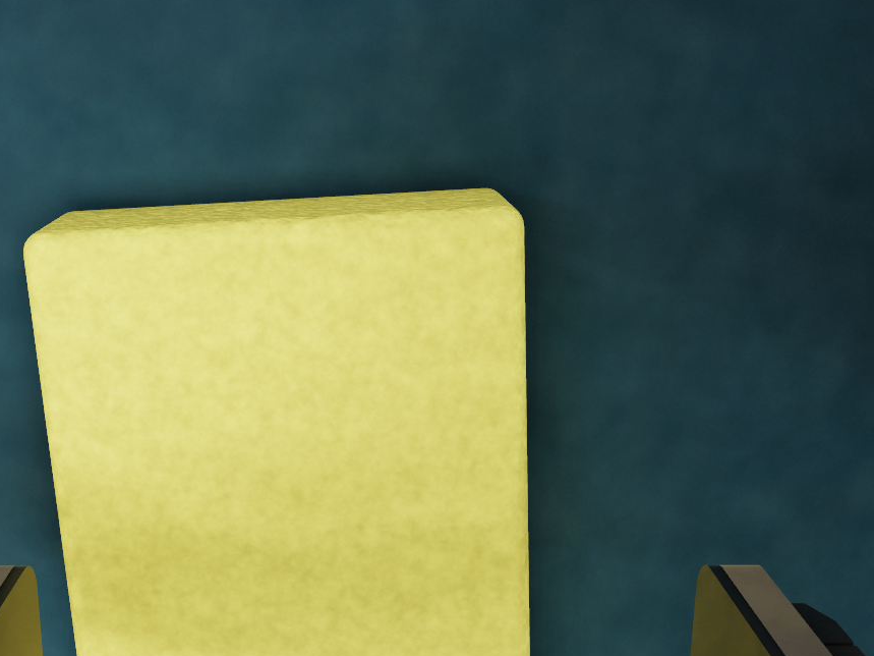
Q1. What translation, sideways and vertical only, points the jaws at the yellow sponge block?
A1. Right 2 millimeters; up 15 millimeters

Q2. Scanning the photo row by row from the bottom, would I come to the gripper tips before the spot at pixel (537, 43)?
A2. Yes

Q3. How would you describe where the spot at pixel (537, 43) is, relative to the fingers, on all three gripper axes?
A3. Right 26 millimeters; up 74 millimeters; forward 45 millimeters

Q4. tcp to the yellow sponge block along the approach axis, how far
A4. 18 millimeters

